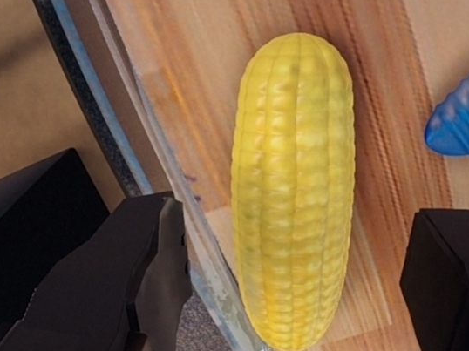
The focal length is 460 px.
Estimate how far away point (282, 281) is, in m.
0.11
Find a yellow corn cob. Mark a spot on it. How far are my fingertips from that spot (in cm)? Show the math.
Where the fingertips would meet: pixel (305, 258), depth: about 9.2 cm
Yellow corn cob: pixel (288, 236), depth: about 10.9 cm
Forward = object depth - fingertip depth = 10.9 - 9.2 = 1.7 cm
Right of the fingertips: about -0.3 cm
Down from the fingertips: about -0.2 cm
Total distance = sqrt(forward^2 + right^2 + down^2) = sqrt(1.7^2 + (-0.3)^2 + (-0.2)^2) = 1.7 cm
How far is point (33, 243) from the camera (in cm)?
38.3
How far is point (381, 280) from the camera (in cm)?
15.4
